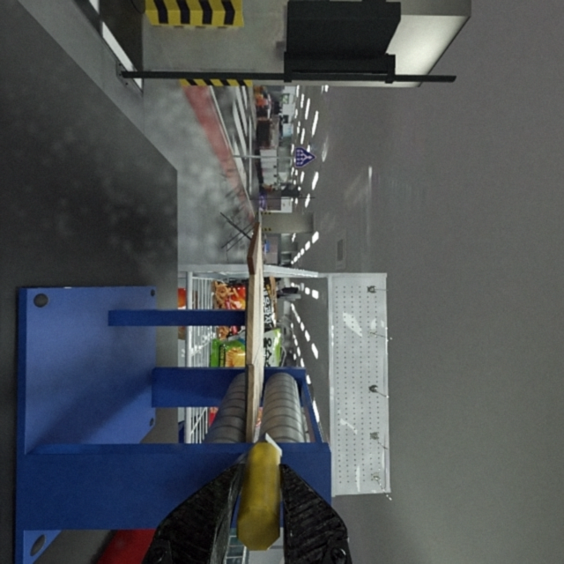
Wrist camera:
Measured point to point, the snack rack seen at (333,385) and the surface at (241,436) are 0.592 metres apart.
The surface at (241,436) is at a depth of 0.185 metres.
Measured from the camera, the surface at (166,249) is 0.361 metres away.
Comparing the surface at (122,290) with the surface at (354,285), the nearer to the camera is the surface at (122,290).
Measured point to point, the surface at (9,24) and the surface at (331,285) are 0.677 metres apart.
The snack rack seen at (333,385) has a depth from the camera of 0.707 metres.
